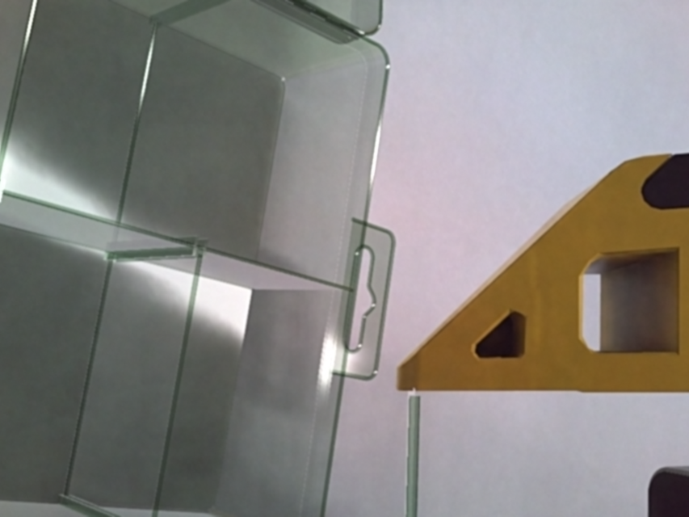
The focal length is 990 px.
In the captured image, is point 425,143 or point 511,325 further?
point 425,143

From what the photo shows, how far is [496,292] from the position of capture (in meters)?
0.111

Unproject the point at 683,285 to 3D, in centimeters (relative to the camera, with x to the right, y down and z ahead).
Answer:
(3.6, 0.3, 10.3)

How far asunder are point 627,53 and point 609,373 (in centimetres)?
33.6

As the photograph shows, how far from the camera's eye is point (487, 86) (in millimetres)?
350

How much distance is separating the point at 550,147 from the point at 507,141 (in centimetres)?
2.6

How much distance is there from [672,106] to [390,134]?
18.2 cm

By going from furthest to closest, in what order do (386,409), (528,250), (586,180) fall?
(586,180) → (386,409) → (528,250)

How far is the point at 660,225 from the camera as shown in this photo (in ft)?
0.343

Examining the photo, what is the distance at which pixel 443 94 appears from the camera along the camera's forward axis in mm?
334

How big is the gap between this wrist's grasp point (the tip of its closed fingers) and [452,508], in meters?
0.245

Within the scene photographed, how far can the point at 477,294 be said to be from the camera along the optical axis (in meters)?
0.113

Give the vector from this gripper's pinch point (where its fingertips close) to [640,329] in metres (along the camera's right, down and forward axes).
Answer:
(0.034, -0.034, 0.025)

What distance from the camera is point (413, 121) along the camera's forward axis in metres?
0.323

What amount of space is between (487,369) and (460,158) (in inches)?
9.21

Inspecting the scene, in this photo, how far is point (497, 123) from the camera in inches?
13.90

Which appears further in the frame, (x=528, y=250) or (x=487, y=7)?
(x=487, y=7)

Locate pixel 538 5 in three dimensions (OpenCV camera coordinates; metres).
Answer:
(0.073, -0.096, 0.372)

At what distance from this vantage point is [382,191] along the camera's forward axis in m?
0.312

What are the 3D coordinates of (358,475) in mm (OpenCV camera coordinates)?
(4, 66, 302)

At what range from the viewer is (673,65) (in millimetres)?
440

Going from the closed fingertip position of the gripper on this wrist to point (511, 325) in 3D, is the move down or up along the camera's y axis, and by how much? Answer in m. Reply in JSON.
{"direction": "up", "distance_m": 0.035}

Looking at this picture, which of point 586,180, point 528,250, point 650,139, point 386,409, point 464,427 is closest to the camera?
point 528,250

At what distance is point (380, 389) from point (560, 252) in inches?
8.09

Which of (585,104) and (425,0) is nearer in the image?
(425,0)

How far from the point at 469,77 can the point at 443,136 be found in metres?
0.027
